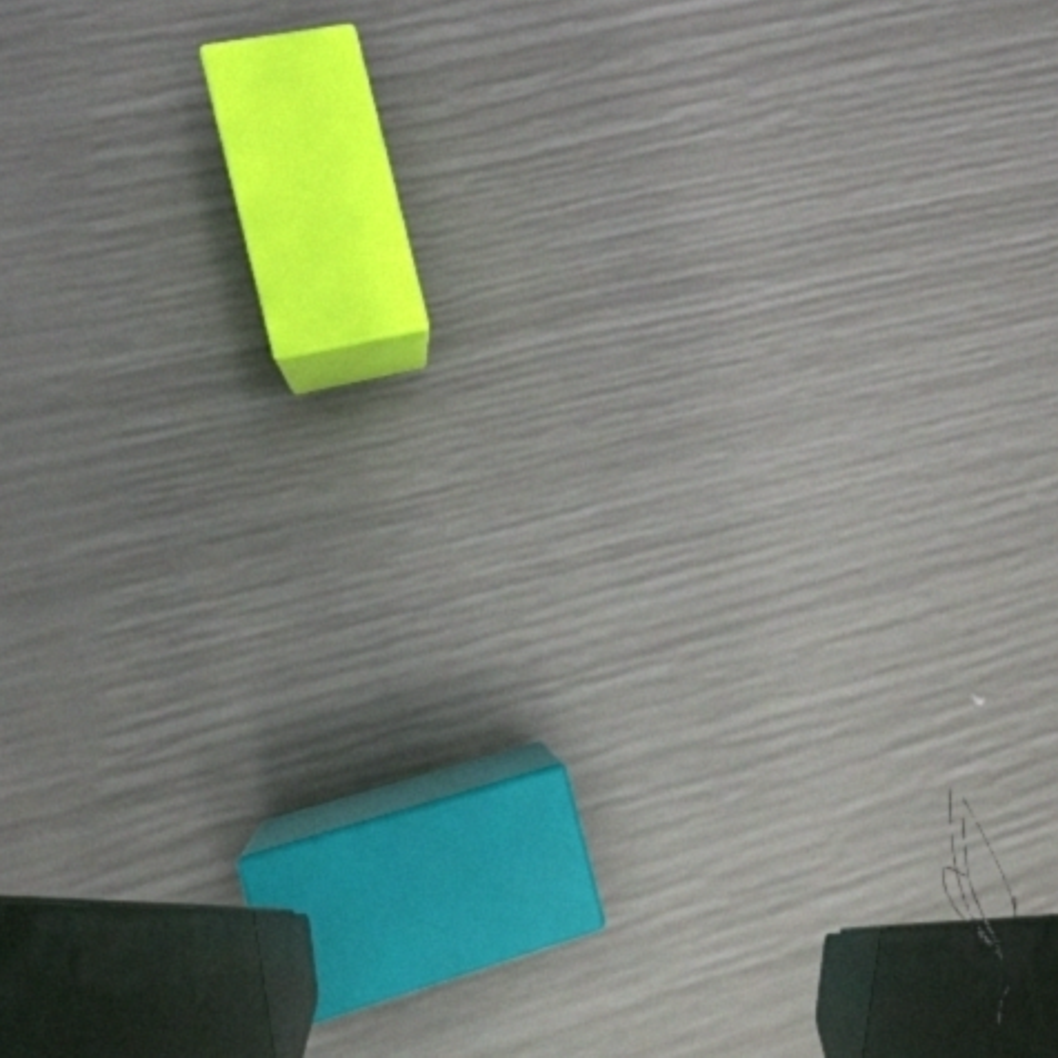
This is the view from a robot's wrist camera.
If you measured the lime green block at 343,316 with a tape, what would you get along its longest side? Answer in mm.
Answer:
around 55 millimeters
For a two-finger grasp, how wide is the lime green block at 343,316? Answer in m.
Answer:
around 0.024 meters
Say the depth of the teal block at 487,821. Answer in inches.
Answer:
around 5.8 inches
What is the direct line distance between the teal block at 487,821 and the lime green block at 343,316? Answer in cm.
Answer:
around 8.0 centimeters
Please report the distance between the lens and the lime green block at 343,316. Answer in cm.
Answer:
around 14.9 centimeters
